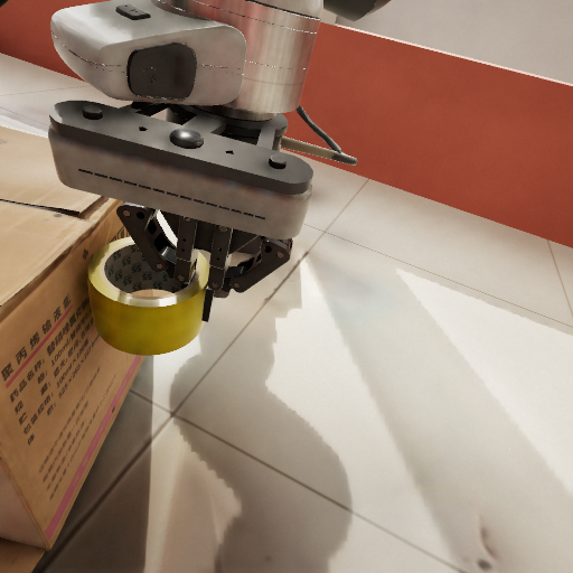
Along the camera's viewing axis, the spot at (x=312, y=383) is 56.7 cm out.
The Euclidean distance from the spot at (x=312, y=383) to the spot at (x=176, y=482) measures 23.0 cm.
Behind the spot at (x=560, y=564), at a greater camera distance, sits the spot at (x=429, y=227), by 66.3 cm.
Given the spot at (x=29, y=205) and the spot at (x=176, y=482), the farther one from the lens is the spot at (x=176, y=482).
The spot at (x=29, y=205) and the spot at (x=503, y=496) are 60.9 cm apart.
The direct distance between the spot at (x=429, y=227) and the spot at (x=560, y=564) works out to 82.7 cm.
